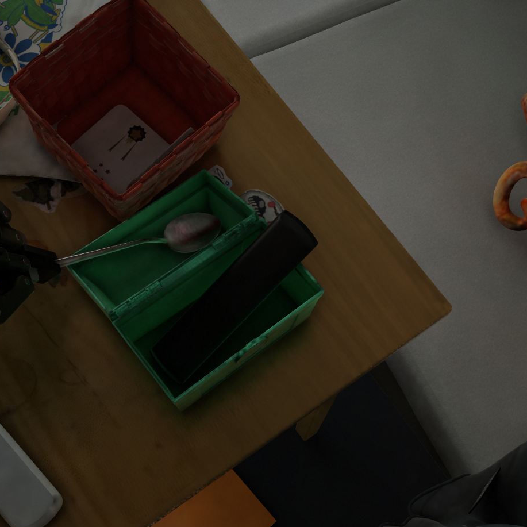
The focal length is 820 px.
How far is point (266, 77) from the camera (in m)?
1.361
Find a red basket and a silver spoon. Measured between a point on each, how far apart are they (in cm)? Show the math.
Red basket: at (120, 67), depth ≈ 71.9 cm
Silver spoon: at (192, 237), depth ≈ 67.6 cm
Difference across the image ≈ 16.6 cm
Depth difference = 71.9 - 67.6 = 4.3 cm
Total distance = sqrt(difference across the image^2 + depth difference^2) = sqrt(16.6^2 + 4.3^2) = 17.1 cm
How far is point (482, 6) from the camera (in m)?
1.439
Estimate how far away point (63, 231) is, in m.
0.680
